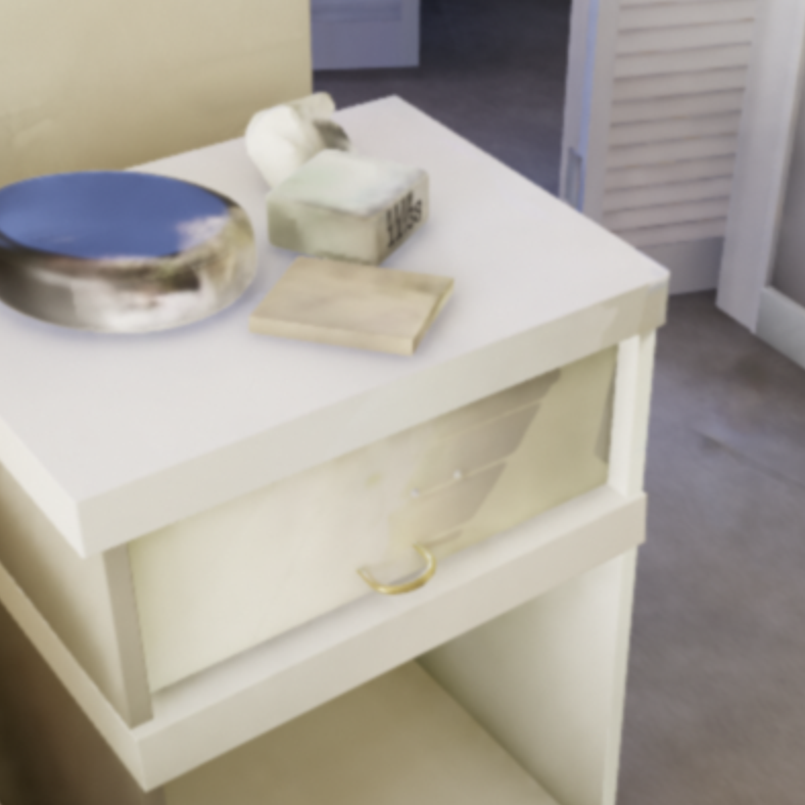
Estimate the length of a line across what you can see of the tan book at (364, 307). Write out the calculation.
True span ~ 11.3 cm
Edge pixels: (267, 293), (434, 317)
Apparent span = sqrt((434 - 267)**2 + (317 - 293)**2) = 169 px
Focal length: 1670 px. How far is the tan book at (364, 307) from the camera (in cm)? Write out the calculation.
Depth = focal length * true span / apparent span = 1670 * 11.3 / 169 = 111.7 cm
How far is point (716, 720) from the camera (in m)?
1.78
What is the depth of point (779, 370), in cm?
233.9
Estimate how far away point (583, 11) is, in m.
2.17
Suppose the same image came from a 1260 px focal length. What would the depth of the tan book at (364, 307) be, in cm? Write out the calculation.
Depth = focal length * true span / apparent span = 1260 * 11.3 / 169 = 84.2 cm
